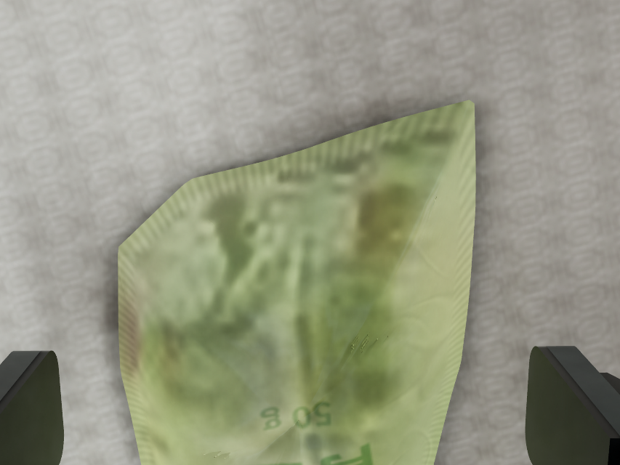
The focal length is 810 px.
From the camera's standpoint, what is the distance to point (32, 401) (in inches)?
5.15

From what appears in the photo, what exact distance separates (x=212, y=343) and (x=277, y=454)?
0.084 feet

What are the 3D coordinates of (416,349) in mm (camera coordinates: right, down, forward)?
(21, 24, 162)

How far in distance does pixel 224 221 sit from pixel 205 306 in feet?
0.059

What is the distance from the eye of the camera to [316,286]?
156 mm

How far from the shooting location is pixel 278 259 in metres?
0.158

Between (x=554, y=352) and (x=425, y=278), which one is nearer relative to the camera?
(x=554, y=352)

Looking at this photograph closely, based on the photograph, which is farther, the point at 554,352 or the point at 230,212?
the point at 230,212

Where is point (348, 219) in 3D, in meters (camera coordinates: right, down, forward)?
(0.008, -0.003, 0.160)

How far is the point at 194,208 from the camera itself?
168 millimetres

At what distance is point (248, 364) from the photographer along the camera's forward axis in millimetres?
156

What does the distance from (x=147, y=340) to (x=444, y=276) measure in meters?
0.063

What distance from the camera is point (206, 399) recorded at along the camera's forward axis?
0.522 ft

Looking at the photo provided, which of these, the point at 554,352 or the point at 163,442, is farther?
the point at 163,442

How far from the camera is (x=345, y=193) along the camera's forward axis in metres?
0.163

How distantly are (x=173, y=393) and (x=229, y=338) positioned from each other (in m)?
0.019

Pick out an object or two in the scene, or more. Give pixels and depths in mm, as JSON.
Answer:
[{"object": "yellow green packet", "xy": [218, 333], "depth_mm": 157}]

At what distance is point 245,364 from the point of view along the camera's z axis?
156 millimetres
